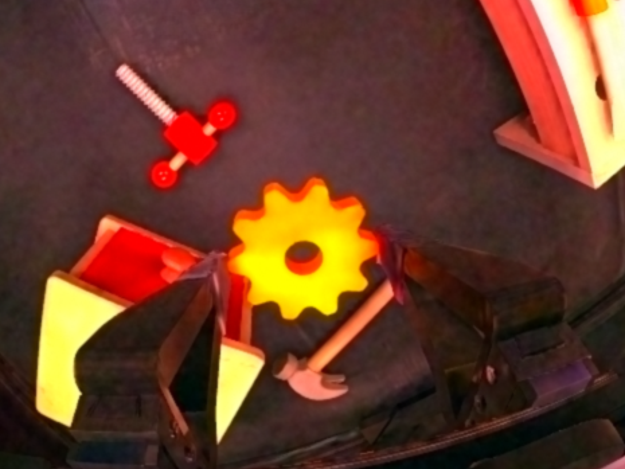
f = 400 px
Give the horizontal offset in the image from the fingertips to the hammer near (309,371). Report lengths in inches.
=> right: 0.8 inches
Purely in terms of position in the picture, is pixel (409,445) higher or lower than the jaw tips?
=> lower
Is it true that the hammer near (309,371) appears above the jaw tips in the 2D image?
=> no
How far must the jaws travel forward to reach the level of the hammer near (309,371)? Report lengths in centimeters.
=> 10.6 centimeters
